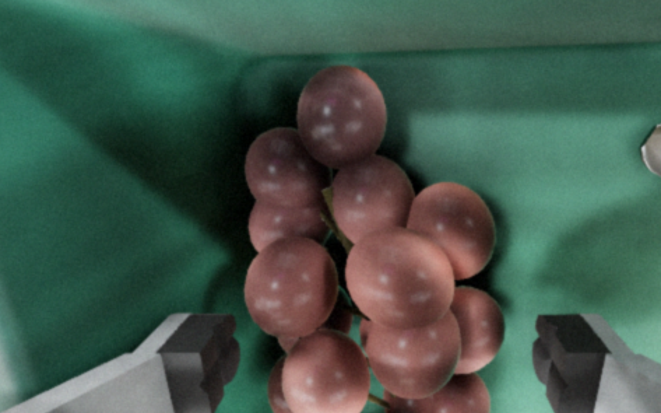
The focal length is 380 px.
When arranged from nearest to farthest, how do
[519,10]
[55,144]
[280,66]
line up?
[519,10], [55,144], [280,66]

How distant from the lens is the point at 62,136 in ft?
0.269

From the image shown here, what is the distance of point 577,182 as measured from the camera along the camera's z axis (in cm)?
9.0

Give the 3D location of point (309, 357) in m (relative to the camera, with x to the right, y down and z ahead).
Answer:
(-0.004, 0.038, 0.097)

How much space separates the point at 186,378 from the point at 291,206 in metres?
0.045

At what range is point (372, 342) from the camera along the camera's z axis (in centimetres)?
8.7

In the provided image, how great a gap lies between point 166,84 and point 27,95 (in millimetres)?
29

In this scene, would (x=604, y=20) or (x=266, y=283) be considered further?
(x=266, y=283)

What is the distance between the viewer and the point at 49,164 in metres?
0.081

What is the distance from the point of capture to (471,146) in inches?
3.90

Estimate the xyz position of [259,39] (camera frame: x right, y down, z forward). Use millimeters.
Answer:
(-15, -38, 90)

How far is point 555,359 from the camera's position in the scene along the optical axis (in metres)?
0.078

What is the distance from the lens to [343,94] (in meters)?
0.088

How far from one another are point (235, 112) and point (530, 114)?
86 mm

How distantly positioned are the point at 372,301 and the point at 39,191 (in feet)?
0.213

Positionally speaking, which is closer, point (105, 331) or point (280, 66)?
point (105, 331)

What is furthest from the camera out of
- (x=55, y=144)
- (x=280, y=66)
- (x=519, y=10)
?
(x=280, y=66)

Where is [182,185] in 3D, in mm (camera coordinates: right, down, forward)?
(-36, -6, 107)

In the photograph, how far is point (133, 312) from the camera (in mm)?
98

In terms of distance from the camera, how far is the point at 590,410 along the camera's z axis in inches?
2.99

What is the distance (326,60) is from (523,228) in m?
0.074

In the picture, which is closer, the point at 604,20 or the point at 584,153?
the point at 604,20

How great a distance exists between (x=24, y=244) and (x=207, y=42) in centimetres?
5.4
